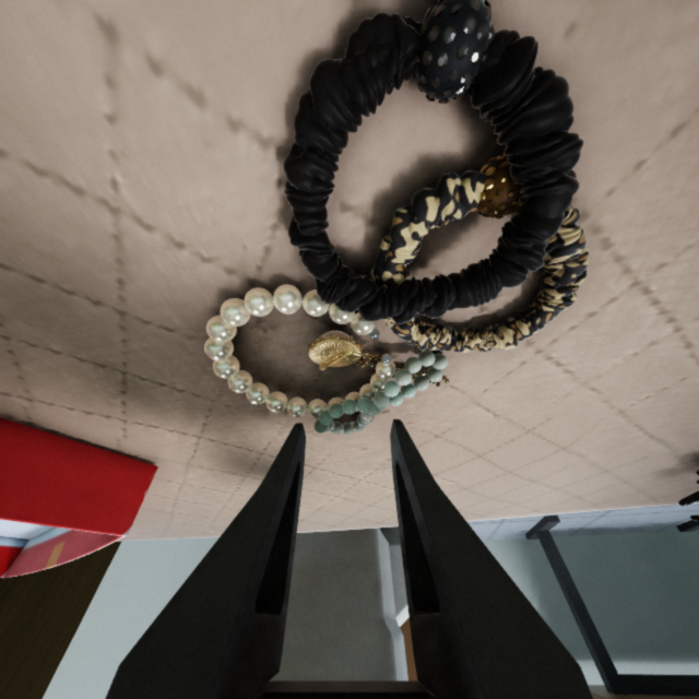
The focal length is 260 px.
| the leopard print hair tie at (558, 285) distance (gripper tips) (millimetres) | 93 |
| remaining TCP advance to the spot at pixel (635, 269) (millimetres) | 14 |
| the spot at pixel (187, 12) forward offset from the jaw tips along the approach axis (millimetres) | 10 |
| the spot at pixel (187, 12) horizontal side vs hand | left |
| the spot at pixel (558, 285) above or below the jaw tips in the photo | above |
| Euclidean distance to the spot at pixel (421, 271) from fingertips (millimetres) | 75 |
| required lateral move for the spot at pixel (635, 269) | right |
